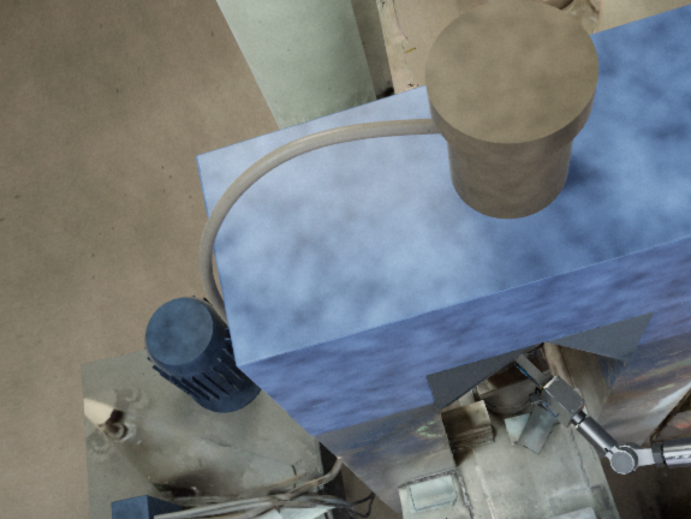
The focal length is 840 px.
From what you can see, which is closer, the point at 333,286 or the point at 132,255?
the point at 333,286

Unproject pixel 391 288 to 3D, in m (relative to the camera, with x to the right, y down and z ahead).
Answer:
(0.061, 0.039, 1.123)

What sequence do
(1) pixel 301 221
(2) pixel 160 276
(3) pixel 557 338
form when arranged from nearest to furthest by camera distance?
(1) pixel 301 221 → (3) pixel 557 338 → (2) pixel 160 276

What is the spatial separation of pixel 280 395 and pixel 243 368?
17.4 cm

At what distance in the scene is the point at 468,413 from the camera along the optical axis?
215.7cm

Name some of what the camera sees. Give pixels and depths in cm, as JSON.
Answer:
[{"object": "hoses", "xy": [334, 499], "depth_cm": 231.1}]

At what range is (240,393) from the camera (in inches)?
97.45

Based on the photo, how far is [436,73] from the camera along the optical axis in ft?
3.170

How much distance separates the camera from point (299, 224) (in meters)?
1.182

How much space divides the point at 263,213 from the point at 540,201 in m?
0.383

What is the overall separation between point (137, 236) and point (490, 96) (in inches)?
106.73

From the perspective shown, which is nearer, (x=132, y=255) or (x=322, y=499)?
(x=322, y=499)

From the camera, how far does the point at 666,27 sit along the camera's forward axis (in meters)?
1.203

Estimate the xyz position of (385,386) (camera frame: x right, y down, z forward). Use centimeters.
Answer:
(6.5, 20.8, 137.7)

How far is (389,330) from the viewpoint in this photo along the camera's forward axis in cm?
113.3

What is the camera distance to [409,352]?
48.90 inches

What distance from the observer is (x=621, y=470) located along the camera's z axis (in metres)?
1.802

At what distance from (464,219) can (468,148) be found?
0.657 feet
